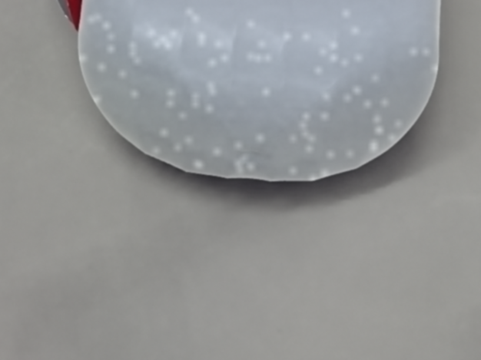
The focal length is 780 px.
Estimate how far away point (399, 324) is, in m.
0.150
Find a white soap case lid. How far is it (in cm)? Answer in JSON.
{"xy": [232, 33], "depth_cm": 12.5}
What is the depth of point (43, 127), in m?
0.164
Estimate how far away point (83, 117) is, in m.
0.166
